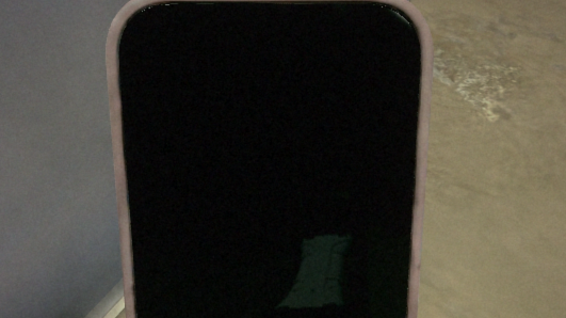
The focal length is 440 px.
From the viewpoint, the point at <549, 10> is farther than the phone located at <262, 206> by approximately 26.9 cm.
The Euclidean distance from the point at <114, 226> to the phone located at <262, 206> measures 18.4 cm.
The distance between the lens and the point at <397, 180> is 10.5 cm.
Between the point at <114, 226> and the point at <384, 43>, the one more in the foreground is the point at <384, 43>.
